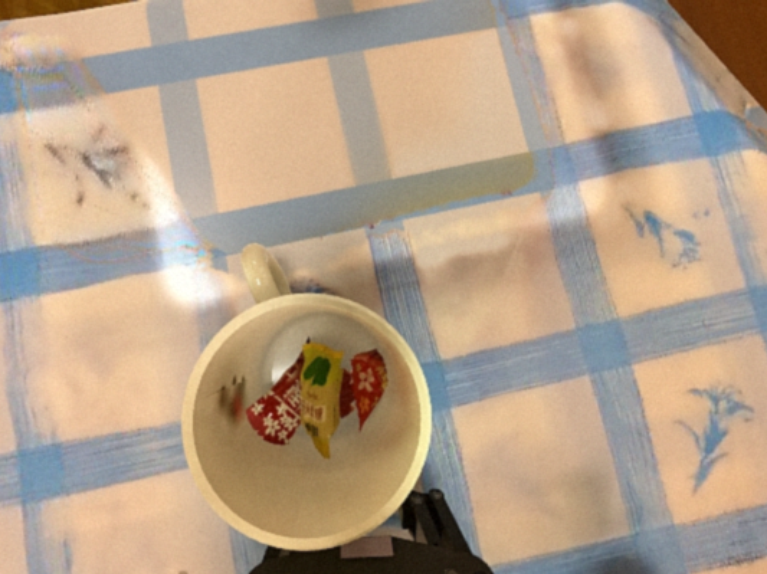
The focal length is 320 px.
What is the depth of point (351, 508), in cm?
11.1
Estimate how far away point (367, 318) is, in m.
0.107
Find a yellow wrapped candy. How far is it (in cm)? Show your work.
Pixel: (315, 367)
Edges: (318, 449), (323, 343)
Apparent span = √((323 - 318)² + (449 - 343)²) = 106 px
Physical span ≈ 4.9 cm
Depth = focal length · physical span / apparent span = 320 · 4.9 / 106 = 14.8 cm
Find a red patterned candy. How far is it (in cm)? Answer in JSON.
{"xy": [279, 425], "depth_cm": 15.6}
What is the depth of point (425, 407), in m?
0.104
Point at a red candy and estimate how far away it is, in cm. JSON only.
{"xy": [373, 369], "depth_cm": 15.9}
